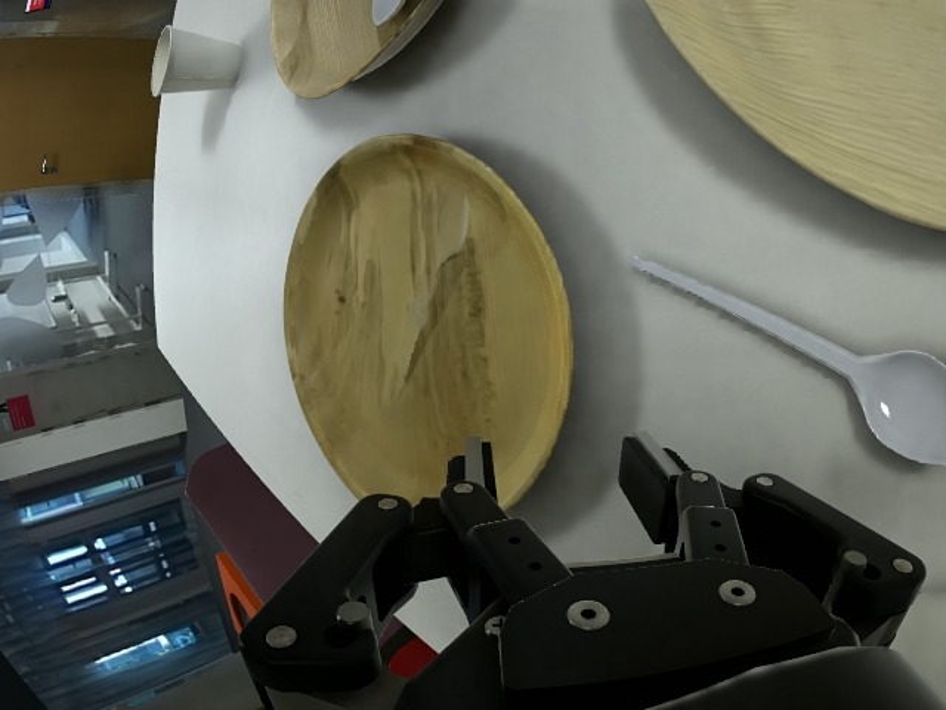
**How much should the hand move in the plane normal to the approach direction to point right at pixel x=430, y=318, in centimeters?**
You'd move 5.2 cm to the left and 2.7 cm up.

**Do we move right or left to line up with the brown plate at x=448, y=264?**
The brown plate at x=448, y=264? left.

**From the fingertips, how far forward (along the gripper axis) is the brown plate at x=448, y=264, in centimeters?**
Approx. 12.3 cm.

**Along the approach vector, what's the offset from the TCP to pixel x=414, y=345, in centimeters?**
14.3 cm along the approach axis.

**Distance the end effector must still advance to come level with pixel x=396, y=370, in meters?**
Close to 0.155 m.

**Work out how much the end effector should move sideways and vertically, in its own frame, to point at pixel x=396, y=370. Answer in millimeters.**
To center pixel x=396, y=370 on the tool axis, the gripper moves 77 mm to the left and 11 mm down.

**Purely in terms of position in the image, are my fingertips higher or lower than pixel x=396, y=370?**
In the image, the fingertips appear lower than pixel x=396, y=370.

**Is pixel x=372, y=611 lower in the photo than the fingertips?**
Yes.

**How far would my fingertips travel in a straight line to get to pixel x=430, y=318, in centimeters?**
14.5 cm, roughly.

